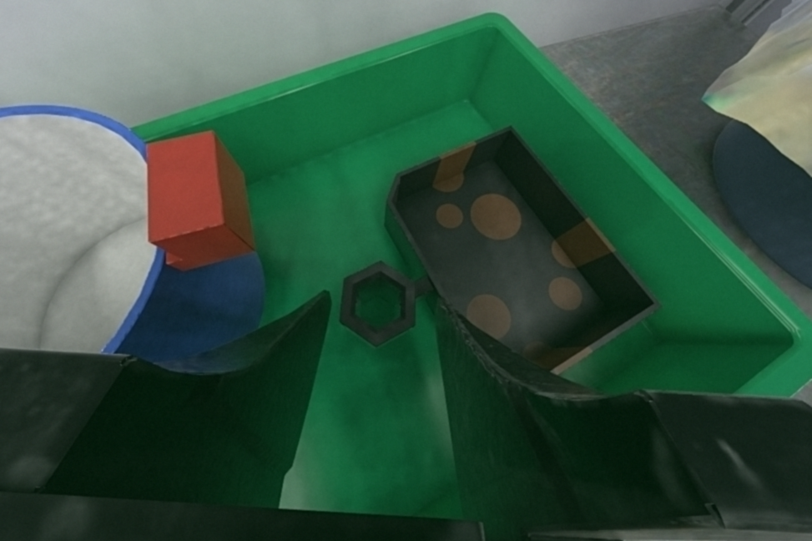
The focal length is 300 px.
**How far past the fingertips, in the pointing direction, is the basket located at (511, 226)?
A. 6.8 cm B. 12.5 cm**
A. 6.8 cm

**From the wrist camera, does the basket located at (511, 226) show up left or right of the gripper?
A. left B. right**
B. right

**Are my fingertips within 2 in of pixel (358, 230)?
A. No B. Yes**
A. No

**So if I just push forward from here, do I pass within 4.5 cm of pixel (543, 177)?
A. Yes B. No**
B. No

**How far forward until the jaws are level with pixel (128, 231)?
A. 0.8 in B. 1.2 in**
B. 1.2 in

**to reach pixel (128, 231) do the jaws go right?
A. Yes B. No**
B. No

